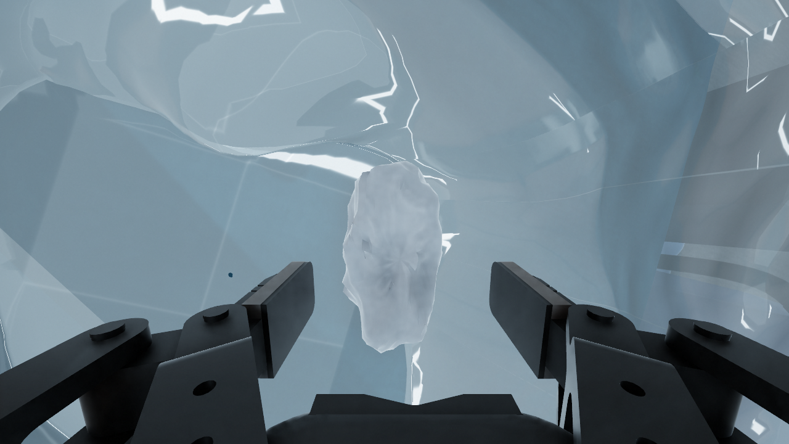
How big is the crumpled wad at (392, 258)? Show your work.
True size ≈ 8.9 cm
Endpoints: (391, 349), (394, 162)
Apparent size = √((394 - 391)² + (349 - 162)²) = 187 px
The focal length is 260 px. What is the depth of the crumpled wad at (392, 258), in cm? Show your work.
Depth = focal length × true size / apparent size = 260 × 8.9 / 187 = 12.4 cm
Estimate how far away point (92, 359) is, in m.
0.046
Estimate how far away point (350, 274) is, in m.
0.117
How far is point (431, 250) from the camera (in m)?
0.123
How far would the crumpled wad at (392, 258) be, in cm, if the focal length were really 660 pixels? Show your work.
Depth = focal length × true size / apparent size = 660 × 8.9 / 187 = 31.4 cm
